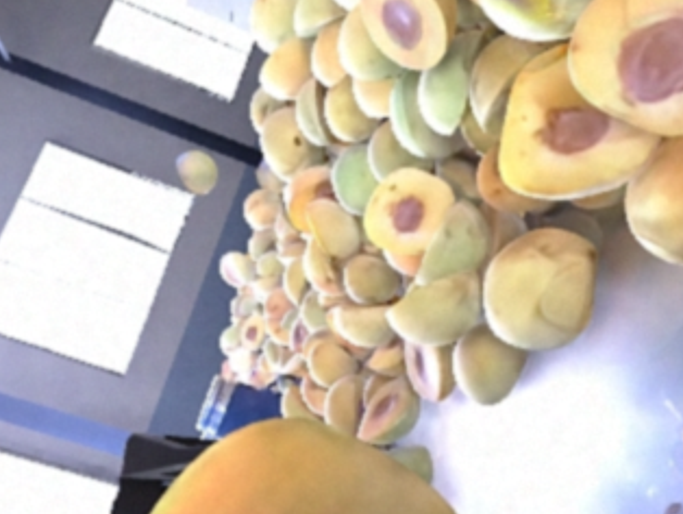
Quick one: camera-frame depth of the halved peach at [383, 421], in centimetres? 43.9 centimetres
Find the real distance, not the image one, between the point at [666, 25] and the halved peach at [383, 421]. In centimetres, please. 33.6 centimetres
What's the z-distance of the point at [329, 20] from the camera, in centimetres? 46.0 centimetres
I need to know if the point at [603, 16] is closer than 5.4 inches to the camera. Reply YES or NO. NO
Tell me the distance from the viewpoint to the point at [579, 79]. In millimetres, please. 233 millimetres
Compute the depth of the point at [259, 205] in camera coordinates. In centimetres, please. 92.9 centimetres
